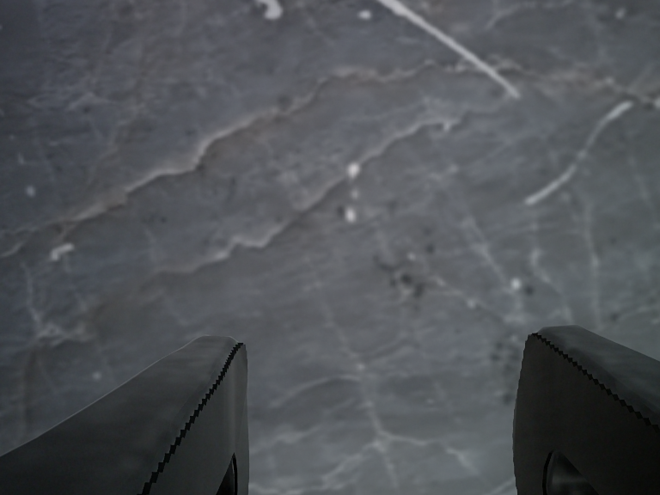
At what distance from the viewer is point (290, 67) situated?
0.539 feet

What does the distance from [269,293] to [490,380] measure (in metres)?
0.048

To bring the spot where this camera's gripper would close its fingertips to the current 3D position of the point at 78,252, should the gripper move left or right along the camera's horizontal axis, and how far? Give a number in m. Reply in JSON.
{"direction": "left", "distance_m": 0.057}

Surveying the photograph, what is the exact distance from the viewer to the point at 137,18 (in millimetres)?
165

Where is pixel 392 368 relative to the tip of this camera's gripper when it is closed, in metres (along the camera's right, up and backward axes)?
(0.007, -0.011, -0.077)

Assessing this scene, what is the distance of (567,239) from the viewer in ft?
0.523

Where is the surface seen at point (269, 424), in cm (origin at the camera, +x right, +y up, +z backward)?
(-1.2, -3.5, -15.2)

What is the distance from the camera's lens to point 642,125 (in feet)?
0.538

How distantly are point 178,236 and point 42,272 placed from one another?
0.028 meters

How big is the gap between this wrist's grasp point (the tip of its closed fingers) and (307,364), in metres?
0.078

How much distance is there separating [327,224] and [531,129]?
0.159 feet

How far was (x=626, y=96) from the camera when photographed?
0.541ft

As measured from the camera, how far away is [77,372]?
0.153 metres

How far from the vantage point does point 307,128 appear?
0.162 m

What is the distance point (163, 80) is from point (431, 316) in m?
0.076

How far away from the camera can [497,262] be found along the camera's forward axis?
0.519 ft

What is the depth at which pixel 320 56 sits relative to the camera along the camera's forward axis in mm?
165

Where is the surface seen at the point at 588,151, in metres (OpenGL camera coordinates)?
(0.055, 0.020, -0.163)

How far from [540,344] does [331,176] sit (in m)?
0.095

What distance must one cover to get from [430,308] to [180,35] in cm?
7.9

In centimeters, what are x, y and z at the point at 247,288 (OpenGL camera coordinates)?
(-1.7, -0.8, -15.6)

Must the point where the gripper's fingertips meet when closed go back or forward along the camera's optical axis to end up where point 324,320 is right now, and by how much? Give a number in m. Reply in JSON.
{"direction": "forward", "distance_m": 0.078}

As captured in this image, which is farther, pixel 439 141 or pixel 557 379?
pixel 439 141

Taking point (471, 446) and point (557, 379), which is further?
point (471, 446)
